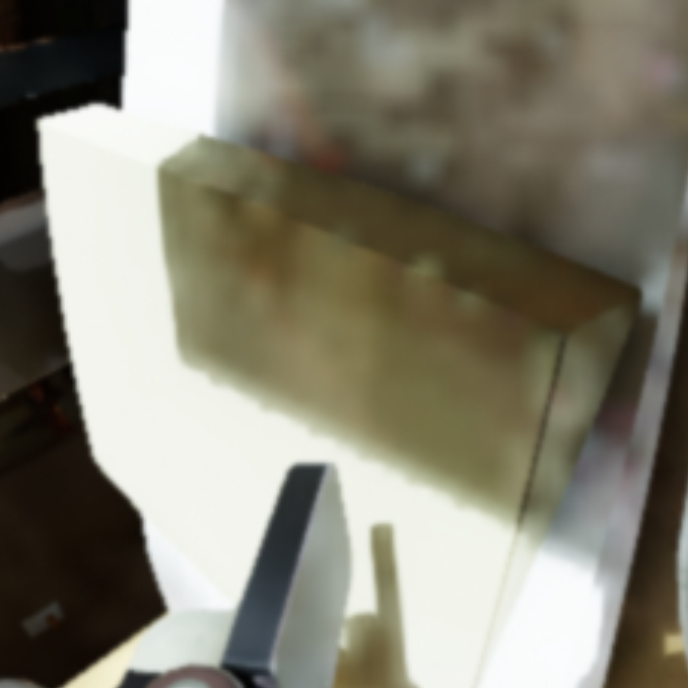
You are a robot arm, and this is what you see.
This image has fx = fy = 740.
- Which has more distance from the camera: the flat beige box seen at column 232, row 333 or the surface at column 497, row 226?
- The flat beige box seen at column 232, row 333
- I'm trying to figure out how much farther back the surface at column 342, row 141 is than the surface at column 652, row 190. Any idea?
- Around 6 cm
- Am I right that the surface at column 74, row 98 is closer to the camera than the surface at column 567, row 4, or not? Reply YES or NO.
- NO
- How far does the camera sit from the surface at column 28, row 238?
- Around 33 cm
